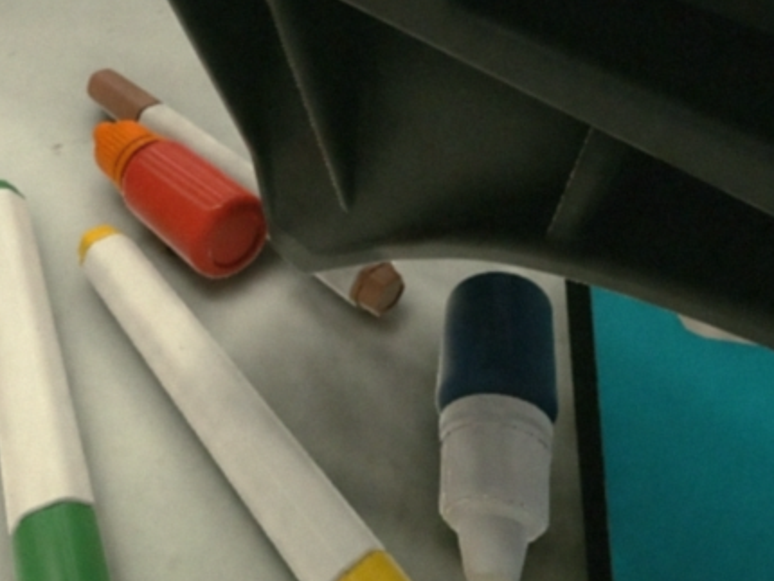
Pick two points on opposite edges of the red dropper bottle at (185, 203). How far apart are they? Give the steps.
Actual span ≈ 2.1 cm
Endpoints: (157, 235), (217, 168)
Span in the image = √((217 − 157)² + (235 − 168)²) = 90 px
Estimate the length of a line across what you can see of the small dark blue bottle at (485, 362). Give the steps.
Actual span ≈ 2.0 cm
Endpoints: (439, 358), (555, 370)
Span in the image = √((555 − 439)² + (370 − 358)²) = 117 px
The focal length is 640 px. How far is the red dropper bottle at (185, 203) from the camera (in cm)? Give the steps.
Depth = focal length × actual span ÷ span in the image = 640 × 2.1 ÷ 90 = 14.9 cm
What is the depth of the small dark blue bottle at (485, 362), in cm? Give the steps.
Depth = focal length × actual span ÷ span in the image = 640 × 2.0 ÷ 117 = 10.9 cm
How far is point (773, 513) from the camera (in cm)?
9.5
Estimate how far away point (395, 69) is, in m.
0.081
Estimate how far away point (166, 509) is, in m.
0.109
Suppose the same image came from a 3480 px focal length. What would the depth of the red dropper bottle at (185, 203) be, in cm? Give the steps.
Depth = focal length × actual span ÷ span in the image = 3480 × 2.1 ÷ 90 = 81.2 cm
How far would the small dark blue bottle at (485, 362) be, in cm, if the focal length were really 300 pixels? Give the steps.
Depth = focal length × actual span ÷ span in the image = 300 × 2.0 ÷ 117 = 5.1 cm
